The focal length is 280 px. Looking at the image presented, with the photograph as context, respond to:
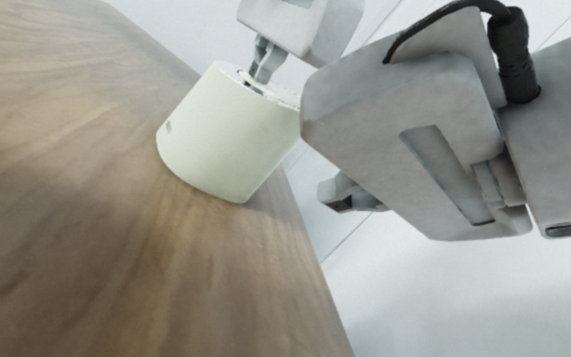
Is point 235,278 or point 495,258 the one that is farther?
point 495,258

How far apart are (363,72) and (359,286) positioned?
393 millimetres

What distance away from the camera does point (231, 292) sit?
228mm

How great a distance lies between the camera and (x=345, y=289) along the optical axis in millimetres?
460

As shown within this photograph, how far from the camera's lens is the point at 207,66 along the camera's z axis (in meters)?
0.917

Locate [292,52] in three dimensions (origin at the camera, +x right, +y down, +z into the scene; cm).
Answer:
(0.6, -11.9, 26.4)

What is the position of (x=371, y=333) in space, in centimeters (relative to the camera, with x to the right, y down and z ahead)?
(11.3, 20.4, 37.1)

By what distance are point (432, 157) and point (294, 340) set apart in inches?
7.29

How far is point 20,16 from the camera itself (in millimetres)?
350

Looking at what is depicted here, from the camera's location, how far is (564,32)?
41.0 cm

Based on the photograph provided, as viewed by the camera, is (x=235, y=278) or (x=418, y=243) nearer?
(x=235, y=278)

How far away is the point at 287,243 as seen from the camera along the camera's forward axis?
0.376 m

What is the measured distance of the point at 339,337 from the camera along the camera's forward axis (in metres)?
0.288

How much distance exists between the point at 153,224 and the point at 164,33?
0.839 m

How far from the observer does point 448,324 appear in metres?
0.305

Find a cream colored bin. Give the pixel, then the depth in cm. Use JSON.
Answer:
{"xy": [264, 127], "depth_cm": 31.0}

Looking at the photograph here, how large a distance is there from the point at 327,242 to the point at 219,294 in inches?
14.70

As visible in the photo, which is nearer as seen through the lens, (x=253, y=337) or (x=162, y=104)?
(x=253, y=337)
